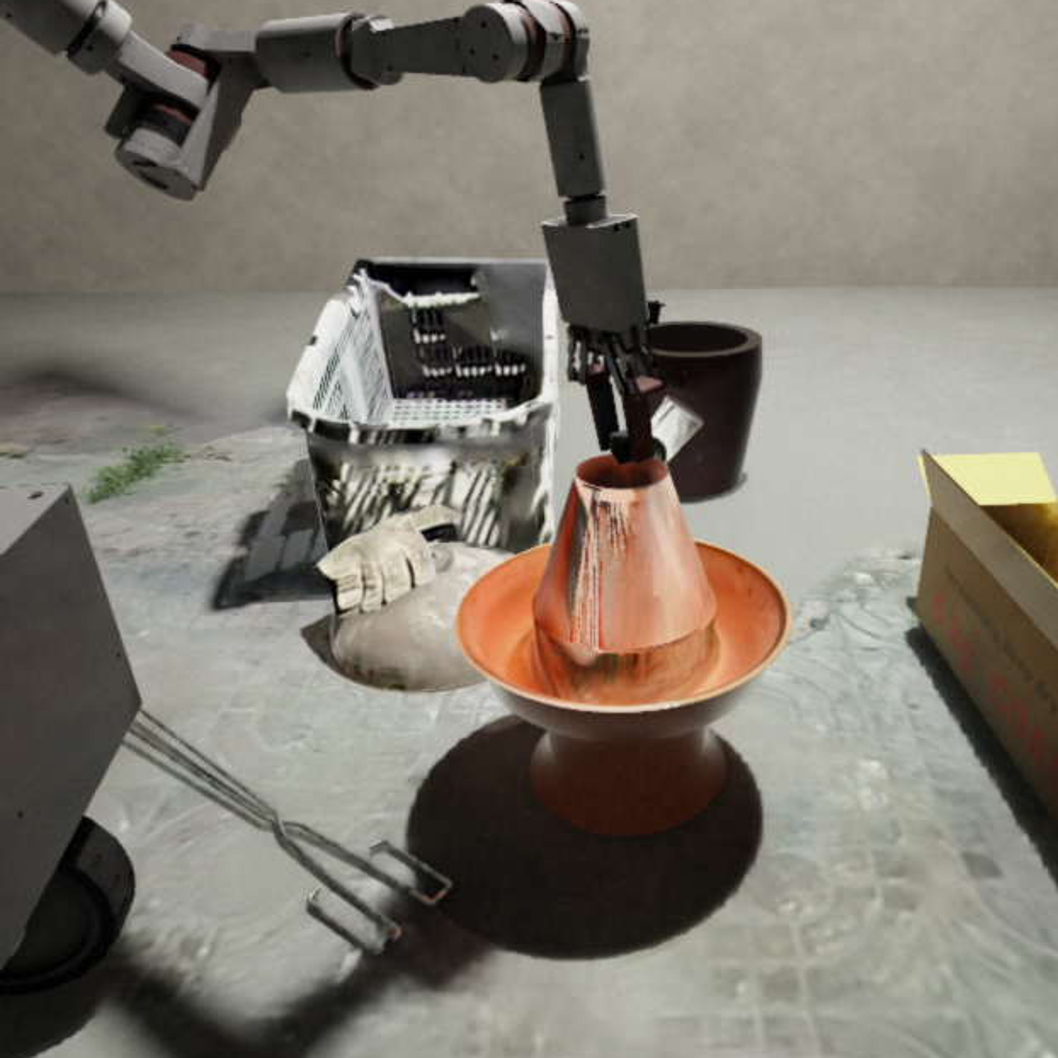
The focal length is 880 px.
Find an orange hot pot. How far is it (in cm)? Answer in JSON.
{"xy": [635, 611], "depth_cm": 77.3}
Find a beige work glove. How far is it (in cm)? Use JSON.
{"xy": [358, 585], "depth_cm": 110.4}
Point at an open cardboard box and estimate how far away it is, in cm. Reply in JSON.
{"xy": [992, 589], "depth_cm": 97.7}
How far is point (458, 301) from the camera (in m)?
1.581
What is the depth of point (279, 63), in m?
0.700
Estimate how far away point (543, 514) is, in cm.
130.5
